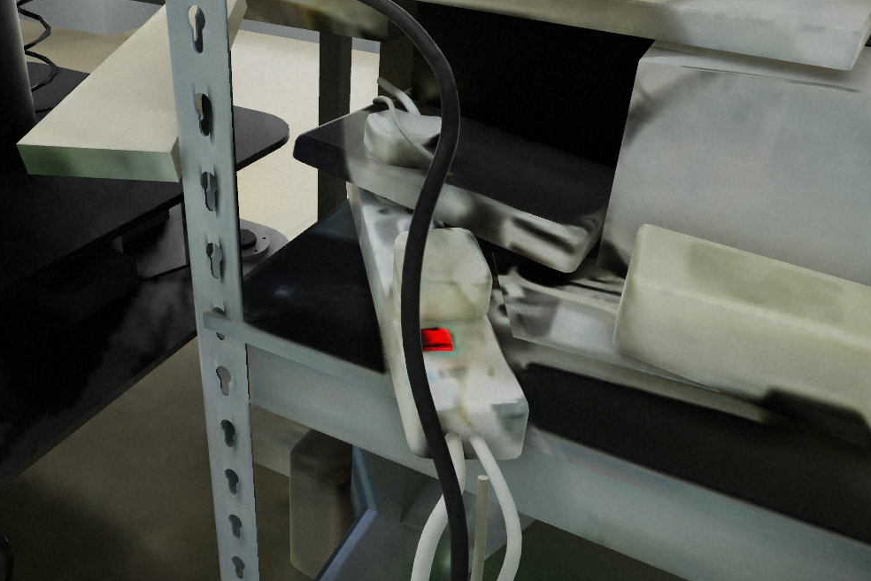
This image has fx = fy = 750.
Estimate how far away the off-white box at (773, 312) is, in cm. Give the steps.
Real span ≈ 6.5 cm
Edges: (740, 399), (793, 264)
Span in pixels = √((793 − 740)² + (399 − 264)²) = 145 px
Distance from the camera = focal length × real span ÷ span in pixels = 750 × 6.5 ÷ 145 = 33.6 cm
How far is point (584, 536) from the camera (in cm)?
34.6
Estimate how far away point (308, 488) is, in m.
0.785
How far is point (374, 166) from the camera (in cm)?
44.3
